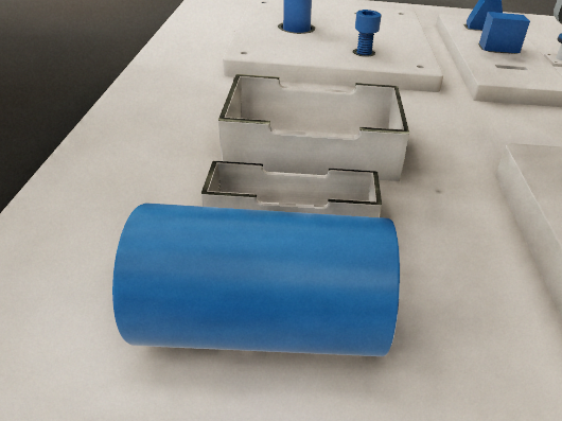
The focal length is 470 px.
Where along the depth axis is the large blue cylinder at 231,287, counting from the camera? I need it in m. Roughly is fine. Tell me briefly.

Depth: 0.09 meters.

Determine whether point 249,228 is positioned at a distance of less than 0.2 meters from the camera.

yep

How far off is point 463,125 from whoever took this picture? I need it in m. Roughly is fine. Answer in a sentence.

It's roughly 0.21 meters from the lens.

